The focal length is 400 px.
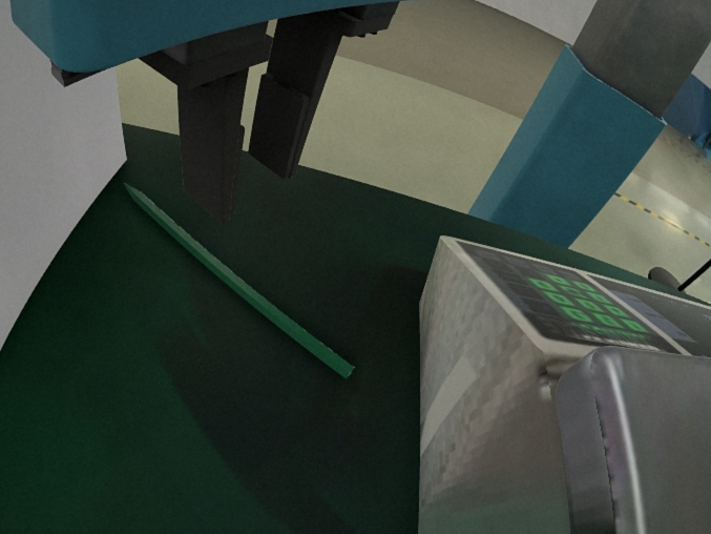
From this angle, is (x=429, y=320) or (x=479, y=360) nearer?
(x=479, y=360)

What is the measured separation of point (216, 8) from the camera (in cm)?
5.9

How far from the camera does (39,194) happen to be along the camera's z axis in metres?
0.143

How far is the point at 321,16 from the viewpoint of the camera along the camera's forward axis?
111 mm

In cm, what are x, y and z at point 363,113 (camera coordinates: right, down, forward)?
(3.8, -72.4, 178.0)

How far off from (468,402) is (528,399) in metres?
0.031

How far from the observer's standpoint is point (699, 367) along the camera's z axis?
76 mm

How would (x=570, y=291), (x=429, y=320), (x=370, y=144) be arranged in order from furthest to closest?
(x=370, y=144) → (x=429, y=320) → (x=570, y=291)

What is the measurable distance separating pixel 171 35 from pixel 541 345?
0.107 metres

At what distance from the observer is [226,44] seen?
74 millimetres

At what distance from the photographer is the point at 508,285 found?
13.6 cm

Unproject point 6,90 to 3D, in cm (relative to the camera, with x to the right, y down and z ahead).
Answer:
(-13.4, -6.5, 10.0)

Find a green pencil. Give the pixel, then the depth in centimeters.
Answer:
(141, 198), 20.0 centimeters

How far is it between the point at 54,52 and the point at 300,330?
0.150 m

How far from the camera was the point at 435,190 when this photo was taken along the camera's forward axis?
1538mm

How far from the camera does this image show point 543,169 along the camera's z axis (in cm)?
47.9

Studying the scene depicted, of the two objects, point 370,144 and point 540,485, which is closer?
point 540,485

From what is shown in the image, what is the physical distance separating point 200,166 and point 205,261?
0.073 meters
